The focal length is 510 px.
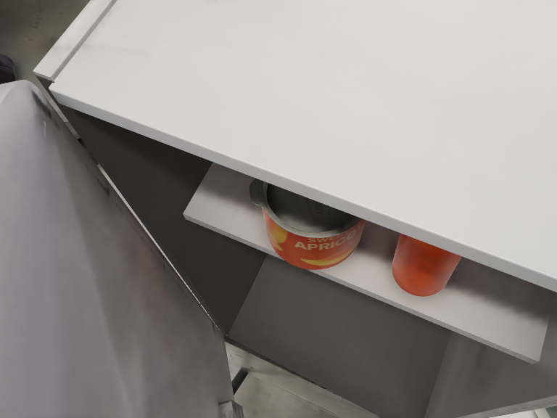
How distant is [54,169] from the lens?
187 mm

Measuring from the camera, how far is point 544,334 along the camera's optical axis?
300 mm

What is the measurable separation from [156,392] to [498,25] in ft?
0.75

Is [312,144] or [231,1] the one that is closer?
[312,144]

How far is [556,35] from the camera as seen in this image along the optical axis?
188 mm

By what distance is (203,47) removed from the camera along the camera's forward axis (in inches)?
7.62

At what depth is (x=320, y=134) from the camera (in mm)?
174

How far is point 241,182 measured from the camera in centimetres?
35.5

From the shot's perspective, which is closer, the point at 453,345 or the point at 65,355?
the point at 65,355

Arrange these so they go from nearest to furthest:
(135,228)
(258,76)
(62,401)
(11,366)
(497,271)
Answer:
1. (11,366)
2. (62,401)
3. (258,76)
4. (135,228)
5. (497,271)

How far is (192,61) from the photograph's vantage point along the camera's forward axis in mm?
191

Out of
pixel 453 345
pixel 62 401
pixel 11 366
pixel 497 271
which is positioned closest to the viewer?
pixel 11 366

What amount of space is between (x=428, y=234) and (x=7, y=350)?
0.12 m

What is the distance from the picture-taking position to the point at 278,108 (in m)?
0.18

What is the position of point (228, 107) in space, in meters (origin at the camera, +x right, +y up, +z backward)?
(-0.018, 0.036, -0.181)

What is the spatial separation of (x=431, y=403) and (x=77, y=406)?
47.2 cm

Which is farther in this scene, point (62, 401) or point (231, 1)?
point (231, 1)

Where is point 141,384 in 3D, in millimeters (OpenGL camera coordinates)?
(-64, -82, -236)

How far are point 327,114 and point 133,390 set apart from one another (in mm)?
146

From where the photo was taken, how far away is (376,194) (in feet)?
0.54

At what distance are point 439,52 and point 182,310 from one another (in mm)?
267

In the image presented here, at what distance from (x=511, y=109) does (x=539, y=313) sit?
0.18 meters

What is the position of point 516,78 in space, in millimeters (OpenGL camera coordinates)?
(84, 46, -180)
